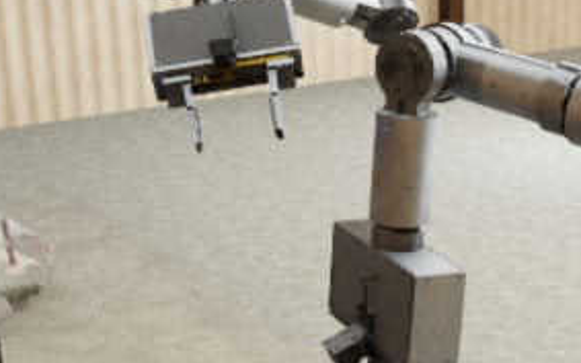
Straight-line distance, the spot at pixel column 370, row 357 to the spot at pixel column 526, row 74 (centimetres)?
26.2 cm
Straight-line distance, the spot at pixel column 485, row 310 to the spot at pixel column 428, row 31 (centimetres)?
164.5 cm
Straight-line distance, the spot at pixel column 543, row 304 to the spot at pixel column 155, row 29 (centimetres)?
147.8 cm
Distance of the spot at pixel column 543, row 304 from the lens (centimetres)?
259.0 cm
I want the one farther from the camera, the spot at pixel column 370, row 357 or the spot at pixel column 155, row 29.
The spot at pixel column 155, row 29
